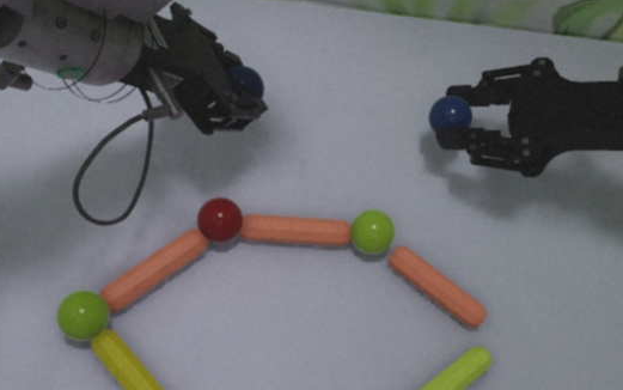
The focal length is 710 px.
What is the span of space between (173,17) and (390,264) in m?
0.24

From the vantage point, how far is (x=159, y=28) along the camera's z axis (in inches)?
17.07

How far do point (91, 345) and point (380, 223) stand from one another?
0.22 metres

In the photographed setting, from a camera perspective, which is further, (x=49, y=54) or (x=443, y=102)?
(x=443, y=102)

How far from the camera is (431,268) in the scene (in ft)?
1.75

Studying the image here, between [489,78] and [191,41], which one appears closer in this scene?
[191,41]

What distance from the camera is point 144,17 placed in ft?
1.23

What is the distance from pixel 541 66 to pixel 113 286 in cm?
34.9

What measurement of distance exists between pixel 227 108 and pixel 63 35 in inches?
5.13

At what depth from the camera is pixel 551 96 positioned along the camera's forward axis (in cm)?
51.6

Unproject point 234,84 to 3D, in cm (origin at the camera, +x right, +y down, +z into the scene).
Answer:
(-5.5, -8.0, 51.7)

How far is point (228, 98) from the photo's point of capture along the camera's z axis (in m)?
0.45

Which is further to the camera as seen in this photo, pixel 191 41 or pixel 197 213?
pixel 197 213

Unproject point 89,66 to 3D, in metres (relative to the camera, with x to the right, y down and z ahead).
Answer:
(-0.114, -0.066, 0.369)

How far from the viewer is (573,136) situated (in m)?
0.50

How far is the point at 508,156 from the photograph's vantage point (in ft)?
1.67

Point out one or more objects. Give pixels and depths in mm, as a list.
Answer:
- orange stick [252,224]: 521 mm
- yellow stick [138,372]: 463 mm
- green ball [379,233]: 521 mm

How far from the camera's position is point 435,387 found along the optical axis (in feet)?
1.62
